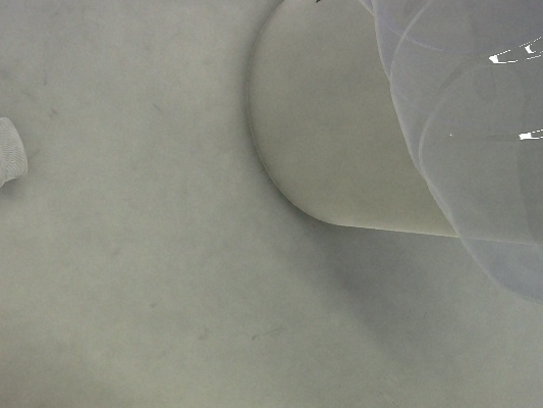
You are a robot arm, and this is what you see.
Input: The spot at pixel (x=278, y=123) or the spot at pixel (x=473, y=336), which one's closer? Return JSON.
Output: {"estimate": "spot at pixel (x=278, y=123)"}
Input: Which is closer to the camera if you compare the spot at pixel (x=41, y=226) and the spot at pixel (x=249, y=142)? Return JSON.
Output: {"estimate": "spot at pixel (x=41, y=226)"}
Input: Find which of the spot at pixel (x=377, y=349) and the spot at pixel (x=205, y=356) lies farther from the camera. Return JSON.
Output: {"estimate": "spot at pixel (x=377, y=349)"}
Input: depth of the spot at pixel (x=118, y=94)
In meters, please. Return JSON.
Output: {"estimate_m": 0.413}
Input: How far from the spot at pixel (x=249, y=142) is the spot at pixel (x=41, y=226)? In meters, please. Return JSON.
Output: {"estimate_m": 0.137}
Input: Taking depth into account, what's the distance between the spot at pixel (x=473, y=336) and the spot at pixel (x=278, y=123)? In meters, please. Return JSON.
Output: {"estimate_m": 0.249}
